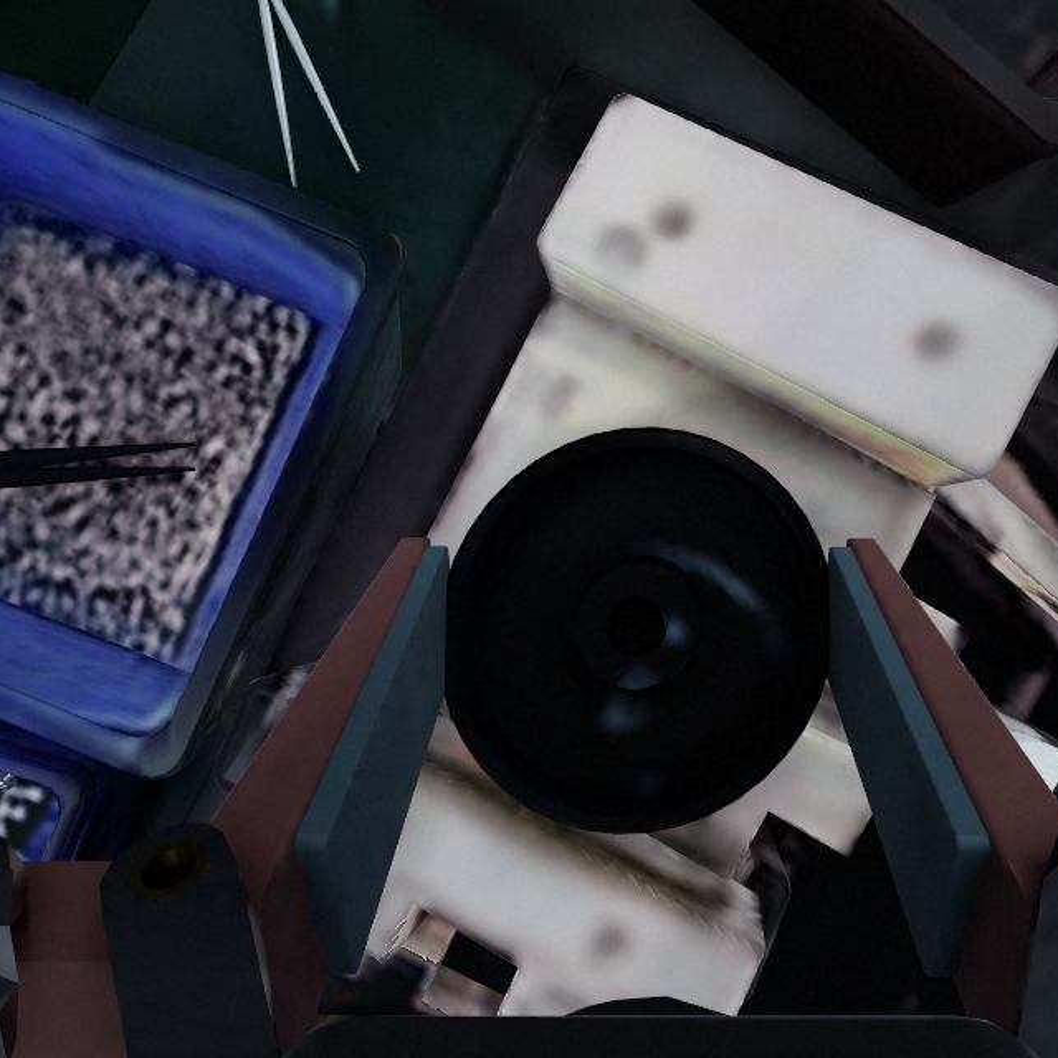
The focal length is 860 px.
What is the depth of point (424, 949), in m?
0.158
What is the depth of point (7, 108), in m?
0.195
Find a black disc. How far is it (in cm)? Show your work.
Pixel: (696, 658)
Opposite edges: (637, 428), (637, 833)
Apparent size = 833 − 428 = 405 px
True size ≈ 6.1 cm
Distance = focal length × true size / apparent size = 860 × 6.1 / 405 = 13.0 cm
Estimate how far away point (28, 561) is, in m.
0.234
